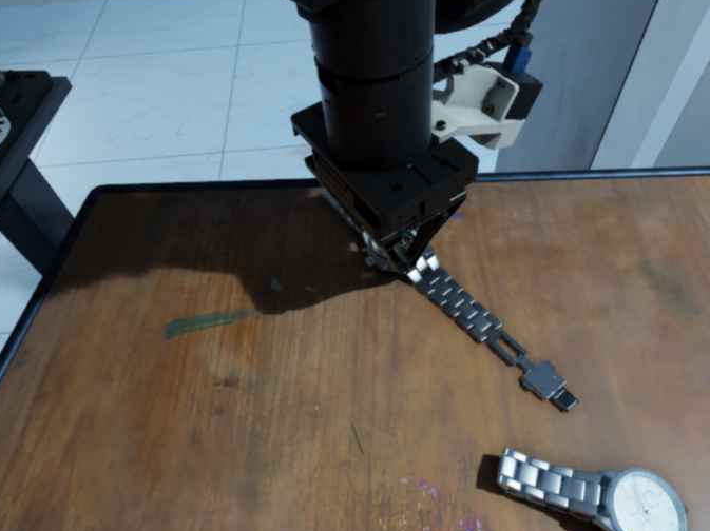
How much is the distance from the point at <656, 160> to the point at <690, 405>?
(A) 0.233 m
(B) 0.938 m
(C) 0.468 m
(A)
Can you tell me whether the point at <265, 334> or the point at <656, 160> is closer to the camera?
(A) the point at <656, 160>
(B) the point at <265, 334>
(B)
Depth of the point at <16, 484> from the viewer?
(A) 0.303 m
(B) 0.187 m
(A)
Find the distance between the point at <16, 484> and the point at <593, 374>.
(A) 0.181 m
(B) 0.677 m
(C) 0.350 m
(C)
